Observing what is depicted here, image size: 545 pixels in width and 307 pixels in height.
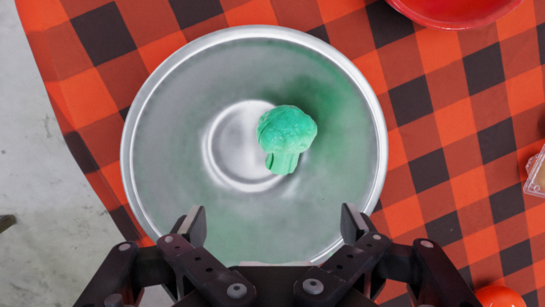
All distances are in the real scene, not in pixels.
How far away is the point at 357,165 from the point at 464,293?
0.531 feet

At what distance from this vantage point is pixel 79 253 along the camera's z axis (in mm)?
1097

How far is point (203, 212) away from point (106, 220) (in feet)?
3.455

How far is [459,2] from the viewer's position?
28.0 cm

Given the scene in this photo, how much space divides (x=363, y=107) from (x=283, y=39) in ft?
0.253

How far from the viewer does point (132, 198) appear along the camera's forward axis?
22.8 centimetres

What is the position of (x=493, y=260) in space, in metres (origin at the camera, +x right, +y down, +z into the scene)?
(0.268, 0.130, 0.385)

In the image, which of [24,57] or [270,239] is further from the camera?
[24,57]

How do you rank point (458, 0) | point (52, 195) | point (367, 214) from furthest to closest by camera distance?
1. point (52, 195)
2. point (458, 0)
3. point (367, 214)

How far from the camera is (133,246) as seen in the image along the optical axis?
142mm

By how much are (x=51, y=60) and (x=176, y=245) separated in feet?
0.724

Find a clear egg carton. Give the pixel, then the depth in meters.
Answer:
(534, 164), 0.323 meters

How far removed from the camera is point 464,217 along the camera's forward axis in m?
0.362

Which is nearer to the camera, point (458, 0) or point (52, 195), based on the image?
point (458, 0)

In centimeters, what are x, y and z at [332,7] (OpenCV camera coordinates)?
(5.4, -13.0, 28.2)

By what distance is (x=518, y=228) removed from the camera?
37.7 centimetres

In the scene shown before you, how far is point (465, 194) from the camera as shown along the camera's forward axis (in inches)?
13.92

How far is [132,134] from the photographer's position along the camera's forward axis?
215 millimetres
